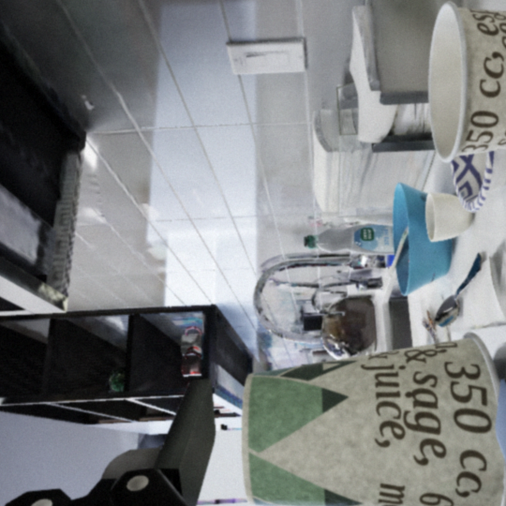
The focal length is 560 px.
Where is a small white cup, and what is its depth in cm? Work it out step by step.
Location: (440, 212)
Endpoints: (448, 194), (448, 238)
Size in pixels = 238 - 194 = 44 px
Real size ≈ 5.6 cm
Distance = focal length × real size / size in pixels = 560 × 5.6 / 44 = 71.3 cm
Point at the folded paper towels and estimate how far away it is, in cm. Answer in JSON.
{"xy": [320, 168], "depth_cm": 96.7}
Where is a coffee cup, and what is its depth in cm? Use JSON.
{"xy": [334, 415], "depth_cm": 24.7}
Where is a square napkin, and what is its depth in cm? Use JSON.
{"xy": [379, 115], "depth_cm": 71.6}
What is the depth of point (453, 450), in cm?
23.9
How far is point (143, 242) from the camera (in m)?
1.528
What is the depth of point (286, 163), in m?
1.169
